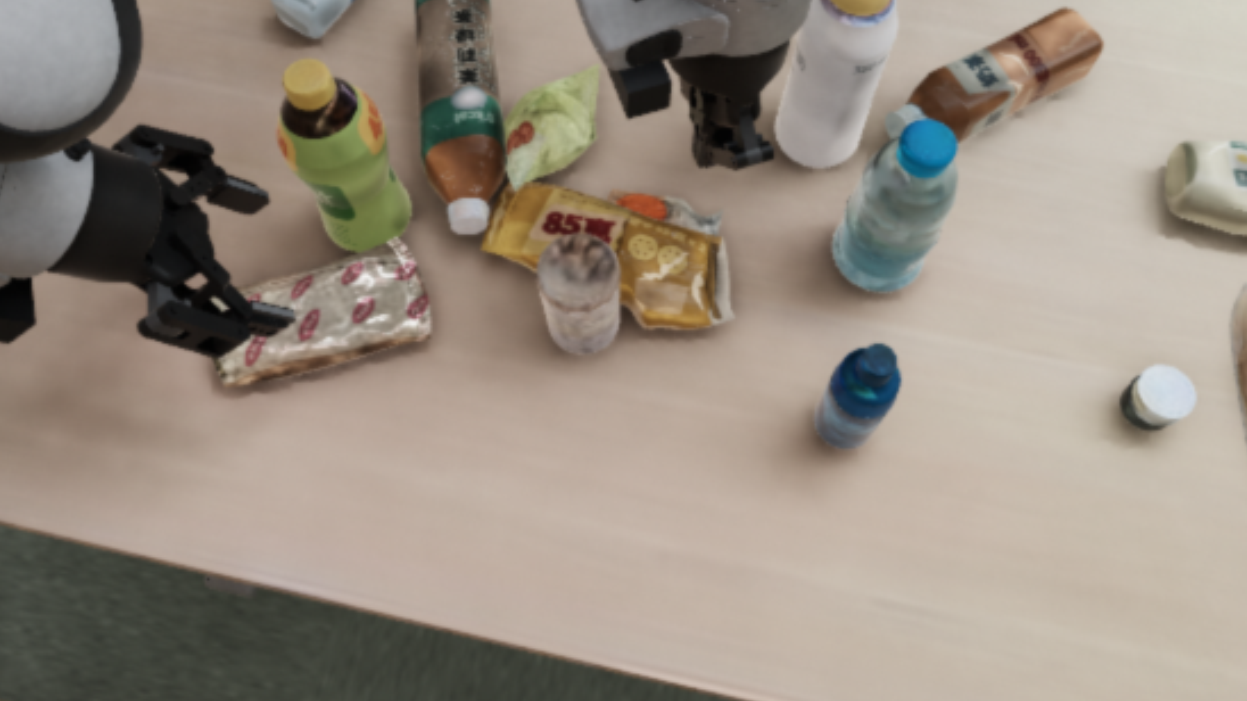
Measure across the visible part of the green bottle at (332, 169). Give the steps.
Physical size ≈ 5.9 cm
Endpoints: (303, 181), (386, 150)
Apparent size = √((386 − 303)² + (181 − 150)²) = 89 px
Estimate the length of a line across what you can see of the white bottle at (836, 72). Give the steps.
Physical size ≈ 6.3 cm
Endpoints: (792, 57), (875, 86)
Apparent size = √((875 − 792)² + (86 − 57)²) = 88 px
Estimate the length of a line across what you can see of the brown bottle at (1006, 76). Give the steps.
Physical size ≈ 6.0 cm
Endpoints: (990, 45), (1023, 109)
Apparent size = √((1023 − 990)² + (109 − 45)²) = 72 px
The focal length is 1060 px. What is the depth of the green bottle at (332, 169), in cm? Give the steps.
Distance from the camera = focal length × physical size ÷ apparent size = 1060 × 5.9 ÷ 89 = 70.3 cm
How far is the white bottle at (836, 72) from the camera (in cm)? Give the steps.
Distance from the camera = focal length × physical size ÷ apparent size = 1060 × 6.3 ÷ 88 = 75.9 cm
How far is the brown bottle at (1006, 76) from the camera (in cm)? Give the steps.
Distance from the camera = focal length × physical size ÷ apparent size = 1060 × 6.0 ÷ 72 = 88.3 cm
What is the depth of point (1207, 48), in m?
0.888
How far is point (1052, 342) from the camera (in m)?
0.767
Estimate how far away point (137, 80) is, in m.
0.885
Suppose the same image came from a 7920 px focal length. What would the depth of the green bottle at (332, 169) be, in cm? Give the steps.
Distance from the camera = focal length × physical size ÷ apparent size = 7920 × 5.9 ÷ 89 = 525.0 cm
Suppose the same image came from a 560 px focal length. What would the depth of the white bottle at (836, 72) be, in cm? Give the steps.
Distance from the camera = focal length × physical size ÷ apparent size = 560 × 6.3 ÷ 88 = 40.1 cm
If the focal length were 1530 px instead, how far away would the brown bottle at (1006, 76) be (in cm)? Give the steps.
Distance from the camera = focal length × physical size ÷ apparent size = 1530 × 6.0 ÷ 72 = 127.5 cm
